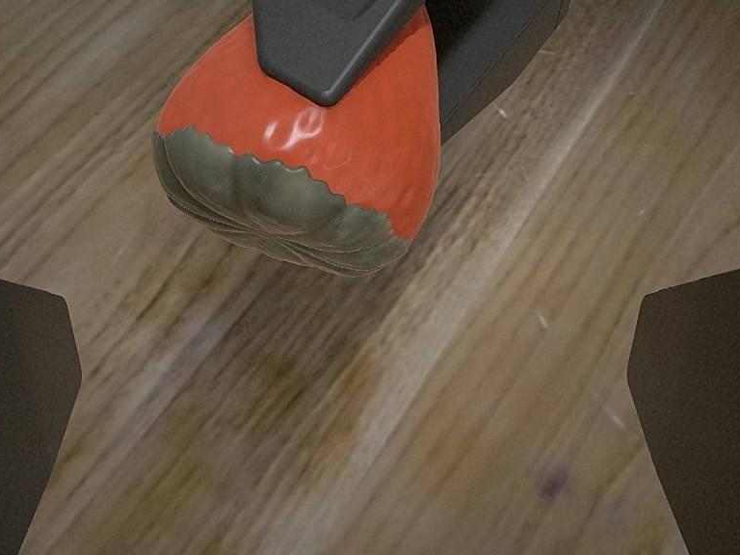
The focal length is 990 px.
**Question:** Can you tell me which is farther away, point x=400, y=477 or point x=265, y=191?
**Answer:** point x=400, y=477

**Question:** Depth of the red toy strawberry @ x=315, y=162 from the viewer? Round it.
**Answer:** about 5 inches

**Question:** Ranking point x=155, y=444 and point x=532, y=41 by distance from the camera, which comes out farther?
**Answer:** point x=155, y=444

